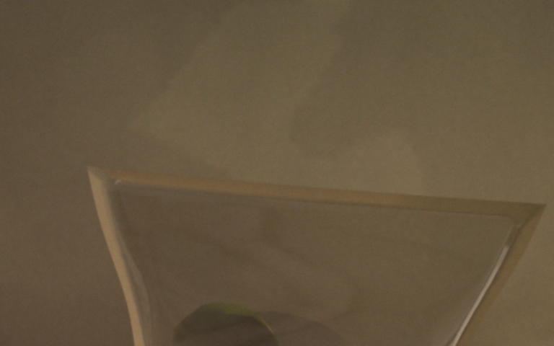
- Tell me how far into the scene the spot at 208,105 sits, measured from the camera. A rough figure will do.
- That's 11 cm.
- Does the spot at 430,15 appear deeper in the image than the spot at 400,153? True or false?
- False
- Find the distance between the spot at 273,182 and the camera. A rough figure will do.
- Its depth is about 12 cm.
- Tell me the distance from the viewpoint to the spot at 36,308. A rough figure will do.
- Its depth is about 15 cm.
